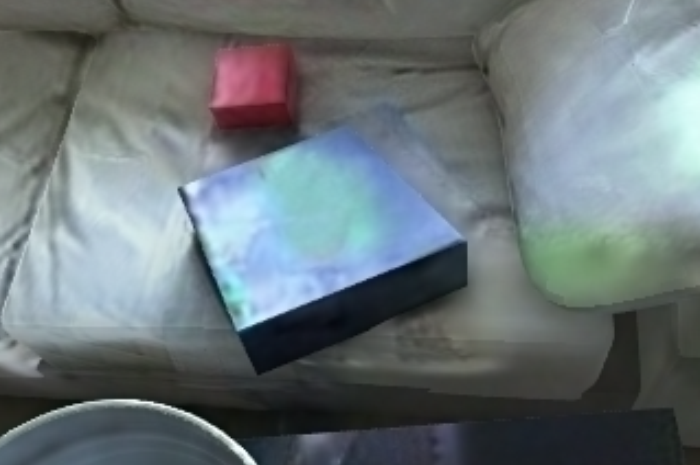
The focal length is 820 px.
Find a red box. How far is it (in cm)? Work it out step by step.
Pixel: (268, 91)
Endpoints: (213, 89), (295, 84)
Apparent size = √((295 − 213)² + (89 − 84)²) = 82 px
Actual size ≈ 12.8 cm
Depth = focal length × actual size ÷ apparent size = 820 × 12.8 ÷ 82 = 128.0 cm
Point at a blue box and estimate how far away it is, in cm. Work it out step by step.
Pixel: (330, 229)
Endpoints: (216, 282), (422, 197)
Apparent size = √((422 − 216)² + (282 − 197)²) = 223 px
Actual size ≈ 29.0 cm
Depth = focal length × actual size ÷ apparent size = 820 × 29.0 ÷ 223 = 106.6 cm
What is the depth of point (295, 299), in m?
1.013
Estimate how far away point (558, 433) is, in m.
0.955
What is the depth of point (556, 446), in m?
0.949
